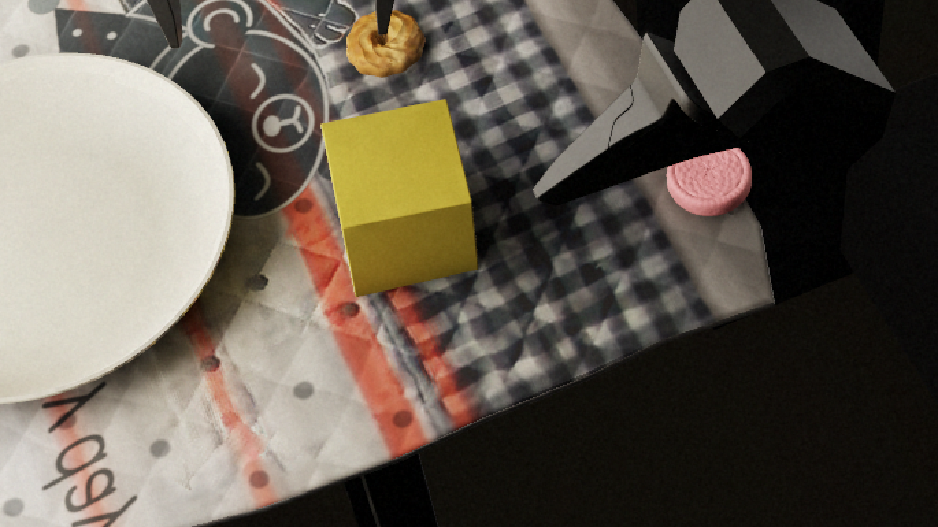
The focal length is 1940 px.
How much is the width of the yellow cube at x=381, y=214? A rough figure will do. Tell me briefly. Best guess: 6 cm.
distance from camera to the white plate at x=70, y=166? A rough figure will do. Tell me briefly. Roughly 95 cm from the viewpoint.
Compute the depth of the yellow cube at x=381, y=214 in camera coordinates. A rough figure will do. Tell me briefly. Looks like 85 cm.
